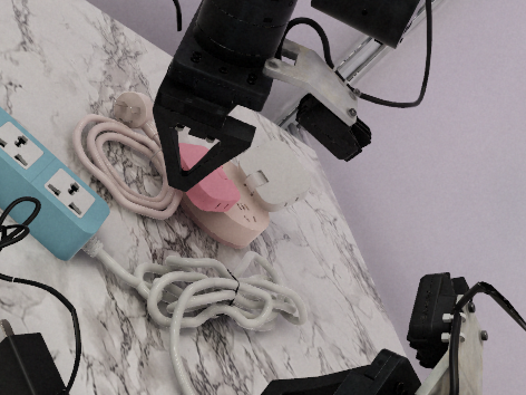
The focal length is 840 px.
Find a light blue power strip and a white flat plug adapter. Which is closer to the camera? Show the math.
Light blue power strip: pixel (20, 157), depth ≈ 57.9 cm
White flat plug adapter: pixel (268, 176), depth ≈ 81.2 cm
Depths: 57.9 < 81.2
Closer: light blue power strip
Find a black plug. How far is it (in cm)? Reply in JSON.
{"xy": [30, 393], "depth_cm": 42.9}
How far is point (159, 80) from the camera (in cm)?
93.4
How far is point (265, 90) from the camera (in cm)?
52.9
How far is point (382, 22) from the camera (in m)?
0.489
